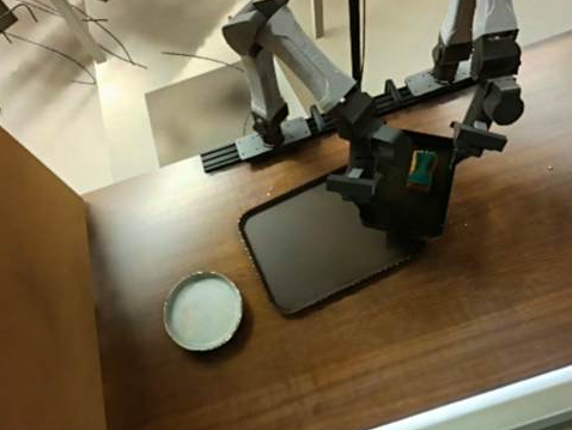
How far is the plate at (195,321) from where the picture was taken?
Answer: 97.9 cm
Tell me how far into the scene the point at (125,315) sits, measured from the camera.
Answer: 103.2 cm
i need the depth for the point at (407,289)
Answer: 95.4 cm
Estimate the distance from the camera to the point at (487,6).
Answer: 77.7 cm
For this image, determine the depth of the point at (103,412).
Answer: 93.1 cm
Tell me the distance from the camera to the point at (346,113).
Answer: 76.2 cm
